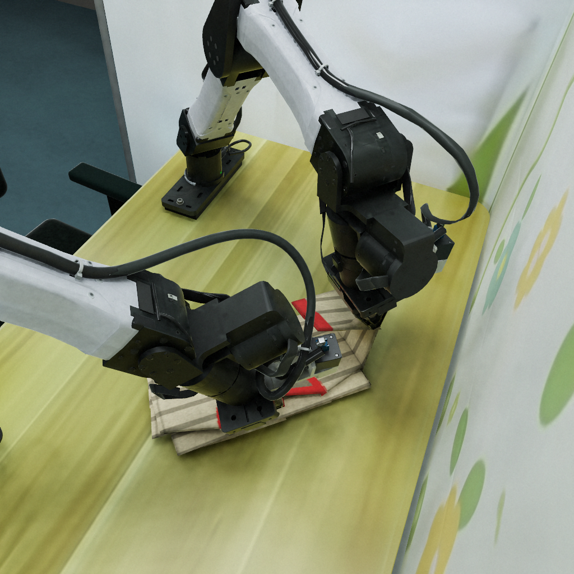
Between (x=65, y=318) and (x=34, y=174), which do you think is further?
(x=34, y=174)

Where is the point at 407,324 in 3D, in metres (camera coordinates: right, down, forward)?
(0.182, 0.057, 0.838)

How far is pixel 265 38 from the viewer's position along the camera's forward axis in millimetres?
576

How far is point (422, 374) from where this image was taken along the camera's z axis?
78.0 cm

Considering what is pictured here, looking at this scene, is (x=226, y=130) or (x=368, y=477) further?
(x=226, y=130)

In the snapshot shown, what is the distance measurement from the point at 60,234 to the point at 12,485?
2.609 ft

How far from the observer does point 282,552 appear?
61.3 centimetres

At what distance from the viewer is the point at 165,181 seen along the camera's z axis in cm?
103.5

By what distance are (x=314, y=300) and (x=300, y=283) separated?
1.021ft

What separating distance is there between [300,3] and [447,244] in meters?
0.320

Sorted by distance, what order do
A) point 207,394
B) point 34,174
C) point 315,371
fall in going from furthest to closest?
point 34,174, point 315,371, point 207,394

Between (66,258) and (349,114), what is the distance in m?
0.287

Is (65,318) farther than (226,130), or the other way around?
(226,130)

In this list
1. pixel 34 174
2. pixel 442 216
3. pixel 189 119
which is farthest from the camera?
pixel 34 174

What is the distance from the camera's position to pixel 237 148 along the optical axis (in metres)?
1.117

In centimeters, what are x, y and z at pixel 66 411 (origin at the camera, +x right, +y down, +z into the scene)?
(-28.3, 15.9, 71.4)

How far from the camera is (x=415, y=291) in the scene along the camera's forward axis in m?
0.545

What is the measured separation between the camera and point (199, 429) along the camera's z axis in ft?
2.240

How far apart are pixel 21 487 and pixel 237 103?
563 millimetres

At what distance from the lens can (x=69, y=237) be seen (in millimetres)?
1319

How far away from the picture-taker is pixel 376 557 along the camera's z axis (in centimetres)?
61.5

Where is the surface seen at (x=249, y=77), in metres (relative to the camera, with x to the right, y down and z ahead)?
(-0.048, -0.269, 0.713)

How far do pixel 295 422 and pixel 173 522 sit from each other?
7.45 inches
